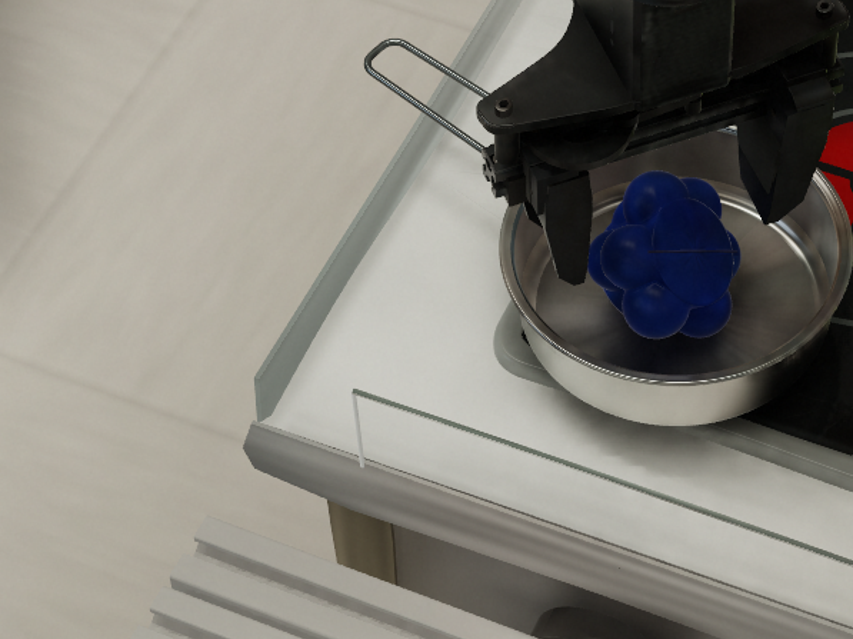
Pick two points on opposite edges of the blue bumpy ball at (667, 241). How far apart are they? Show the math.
True size ≈ 4.6 cm
Endpoints: (649, 338), (679, 178)
Apparent size = √((679 − 649)² + (338 − 178)²) = 163 px
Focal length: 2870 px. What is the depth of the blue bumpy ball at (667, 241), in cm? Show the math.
Depth = focal length × true size / apparent size = 2870 × 4.6 / 163 = 81.0 cm
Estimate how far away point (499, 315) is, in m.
0.82
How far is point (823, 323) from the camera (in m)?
0.78
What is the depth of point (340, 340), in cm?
82.0
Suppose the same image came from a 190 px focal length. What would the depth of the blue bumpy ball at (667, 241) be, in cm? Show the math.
Depth = focal length × true size / apparent size = 190 × 4.6 / 163 = 5.4 cm
